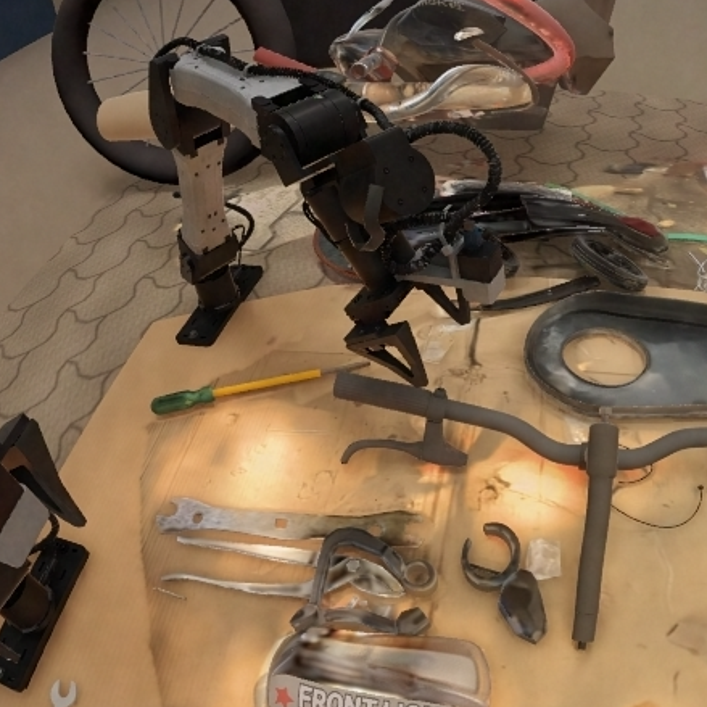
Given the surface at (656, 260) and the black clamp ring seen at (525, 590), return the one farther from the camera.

Between the surface at (656, 260) and the black clamp ring seen at (525, 590), the one lying at greater depth is the surface at (656, 260).

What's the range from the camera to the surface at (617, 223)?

The estimated depth of the surface at (617, 223) from the camera is 959 mm.

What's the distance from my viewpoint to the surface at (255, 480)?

The z-distance from the camera to the surface at (255, 480) is 747 mm.

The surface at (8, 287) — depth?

The surface at (8, 287) is at a depth of 1257 mm.

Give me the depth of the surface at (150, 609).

From the viewpoint of this photo, the surface at (150, 609) is 640 mm away.

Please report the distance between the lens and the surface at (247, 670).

The depth of the surface at (247, 670) is 571 mm.

